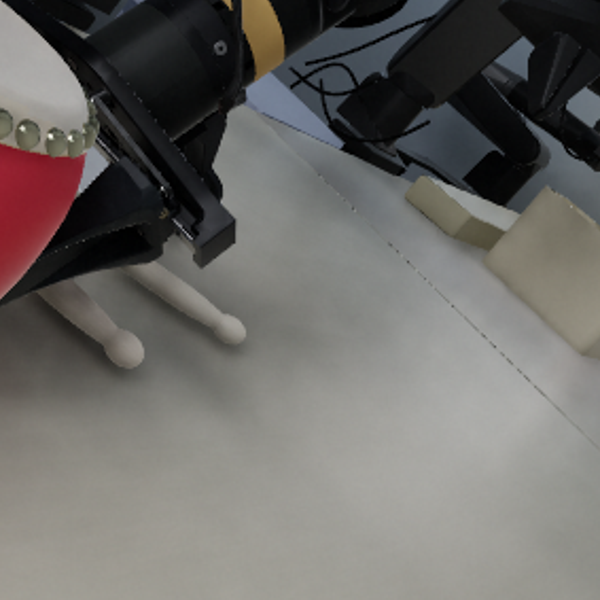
Distance of the beige box seen at 565,246 from the lens?
Options: 147.4 cm | 81.8 cm
Answer:
147.4 cm
what depth is the beige angular block seen at 452,208 at
Options: 310.1 cm | 149.9 cm
Answer:
149.9 cm
What's the camera depth reading for the wooden drumstick seen at 90,323?
Options: 22.9 cm | 45.6 cm | 11.5 cm
Answer:
45.6 cm
